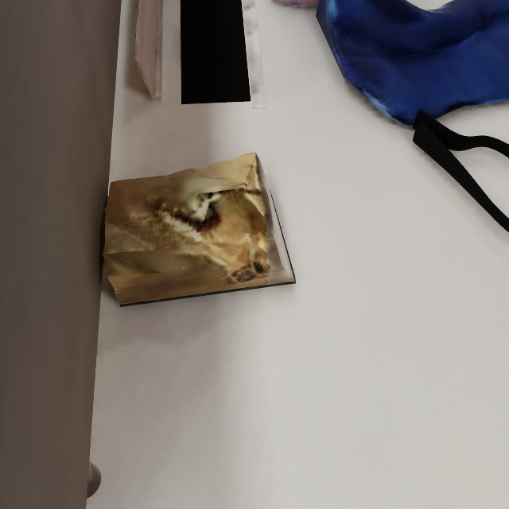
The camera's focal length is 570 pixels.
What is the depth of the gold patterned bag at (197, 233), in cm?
43.7
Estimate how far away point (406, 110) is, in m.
0.536
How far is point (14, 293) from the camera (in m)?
0.261
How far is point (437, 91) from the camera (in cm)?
54.9
